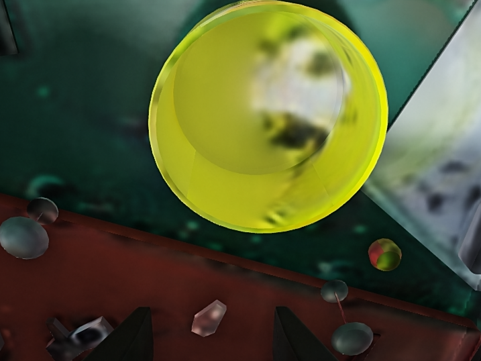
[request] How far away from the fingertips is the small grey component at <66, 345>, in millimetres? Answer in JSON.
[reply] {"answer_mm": 40}
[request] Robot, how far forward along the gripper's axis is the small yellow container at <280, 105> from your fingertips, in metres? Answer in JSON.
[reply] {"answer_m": 0.011}
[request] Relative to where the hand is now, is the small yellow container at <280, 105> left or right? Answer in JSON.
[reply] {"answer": "right"}
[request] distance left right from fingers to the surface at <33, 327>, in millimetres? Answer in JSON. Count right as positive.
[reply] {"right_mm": -48}
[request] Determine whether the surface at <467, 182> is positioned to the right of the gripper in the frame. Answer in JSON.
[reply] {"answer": true}
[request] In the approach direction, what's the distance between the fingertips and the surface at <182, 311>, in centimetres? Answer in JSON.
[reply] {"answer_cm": 0.8}
